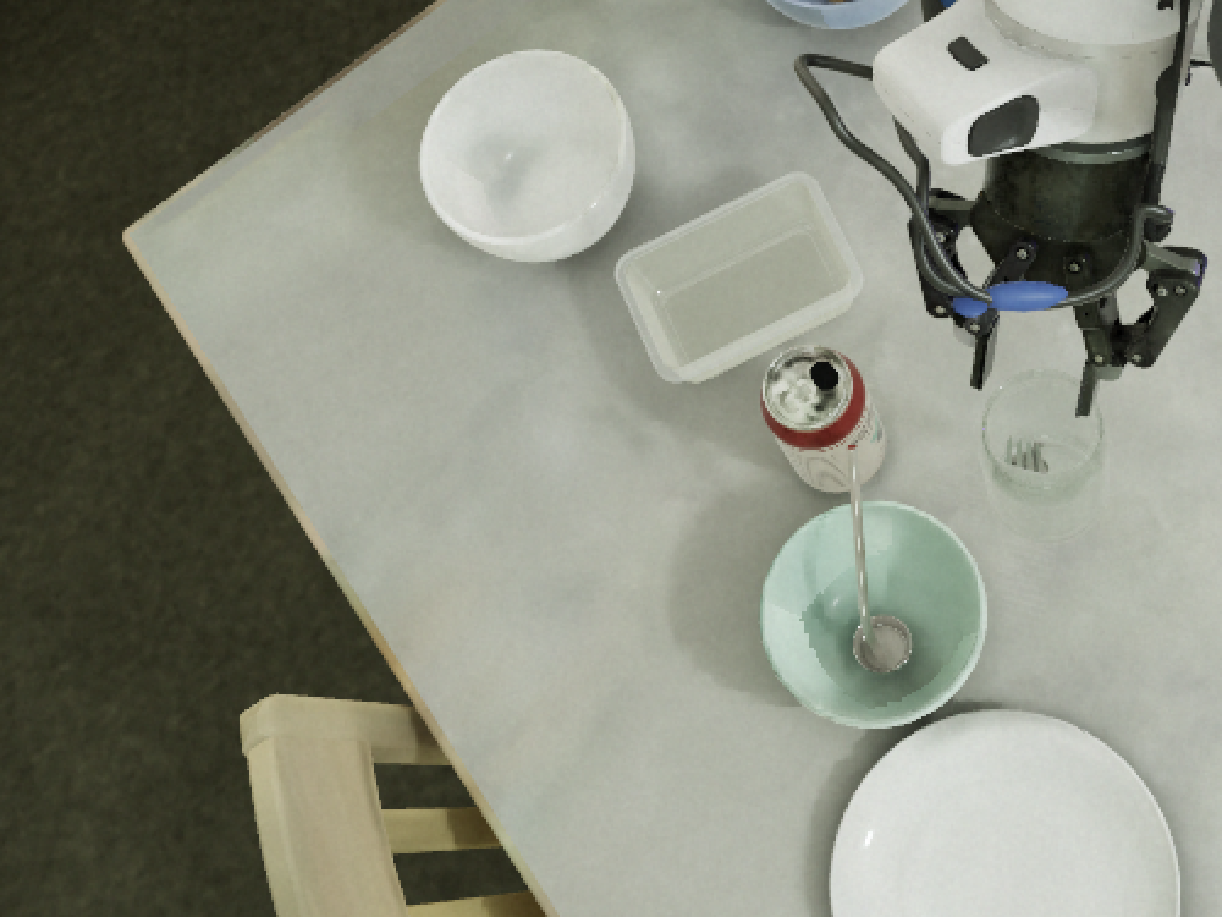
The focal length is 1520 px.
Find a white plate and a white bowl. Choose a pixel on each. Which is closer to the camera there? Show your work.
White plate: pixel (983, 910), depth ≈ 91.5 cm
White bowl: pixel (558, 121), depth ≈ 110.6 cm
Depths: 91.5 < 110.6
Closer to the camera: white plate
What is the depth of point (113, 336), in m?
2.029
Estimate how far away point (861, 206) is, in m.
1.065
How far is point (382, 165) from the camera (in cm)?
114.0
